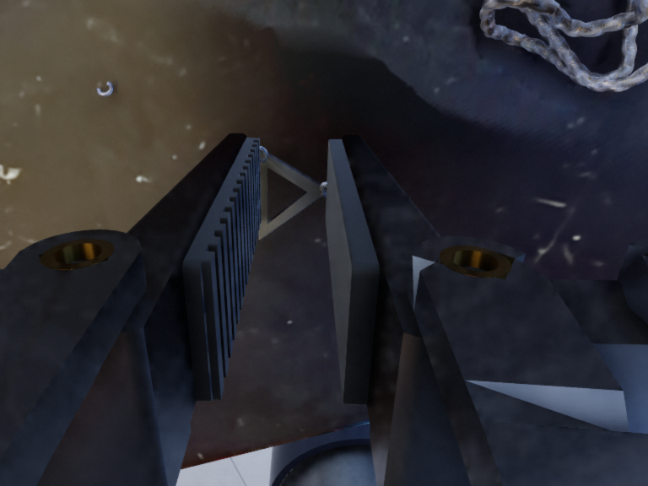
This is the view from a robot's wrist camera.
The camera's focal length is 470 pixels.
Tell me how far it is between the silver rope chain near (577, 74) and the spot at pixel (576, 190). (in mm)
Around 35 millimeters
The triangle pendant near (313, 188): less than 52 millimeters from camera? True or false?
False
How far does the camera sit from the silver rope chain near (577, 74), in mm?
Around 115 millimeters
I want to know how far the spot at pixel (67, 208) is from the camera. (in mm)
Around 134 millimeters
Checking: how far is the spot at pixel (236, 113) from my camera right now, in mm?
Around 125 millimeters
